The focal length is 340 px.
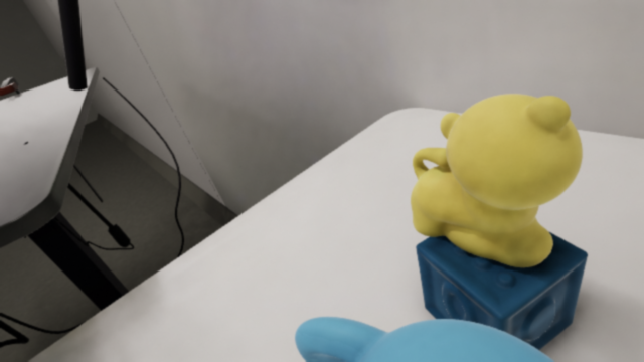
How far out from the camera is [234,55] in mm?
748

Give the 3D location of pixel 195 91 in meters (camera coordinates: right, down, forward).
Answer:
(-0.390, -0.278, 1.064)

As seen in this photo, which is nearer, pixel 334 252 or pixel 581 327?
pixel 581 327

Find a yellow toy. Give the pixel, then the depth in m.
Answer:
(509, 186), 0.118 m

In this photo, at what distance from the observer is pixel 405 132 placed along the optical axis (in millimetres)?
399

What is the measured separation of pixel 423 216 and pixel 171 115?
148.9 cm

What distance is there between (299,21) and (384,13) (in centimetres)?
17.0

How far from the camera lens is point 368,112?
0.525 meters

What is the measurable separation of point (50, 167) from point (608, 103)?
0.477 metres

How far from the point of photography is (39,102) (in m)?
0.650

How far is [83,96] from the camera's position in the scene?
1.876ft

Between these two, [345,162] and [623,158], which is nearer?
[623,158]

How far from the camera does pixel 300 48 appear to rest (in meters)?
0.565

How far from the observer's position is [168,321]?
25.7 centimetres

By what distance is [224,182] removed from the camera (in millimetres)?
1407

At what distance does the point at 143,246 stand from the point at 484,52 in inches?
68.57

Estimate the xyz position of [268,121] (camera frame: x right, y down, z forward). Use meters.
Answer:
(-0.125, -0.139, 0.800)

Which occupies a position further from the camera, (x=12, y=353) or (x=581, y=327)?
(x=12, y=353)
